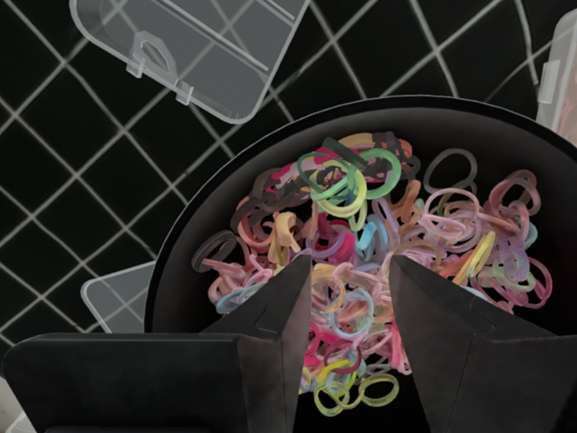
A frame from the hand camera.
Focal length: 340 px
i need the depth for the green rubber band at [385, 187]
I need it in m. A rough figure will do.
0.13

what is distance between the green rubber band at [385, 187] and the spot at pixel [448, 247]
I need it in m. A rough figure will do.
0.05

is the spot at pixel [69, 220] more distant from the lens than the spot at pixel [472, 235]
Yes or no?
Yes

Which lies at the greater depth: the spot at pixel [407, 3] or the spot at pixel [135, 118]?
spot at pixel [135, 118]

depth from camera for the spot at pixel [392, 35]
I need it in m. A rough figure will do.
0.16

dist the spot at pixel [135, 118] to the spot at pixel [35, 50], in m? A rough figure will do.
0.05

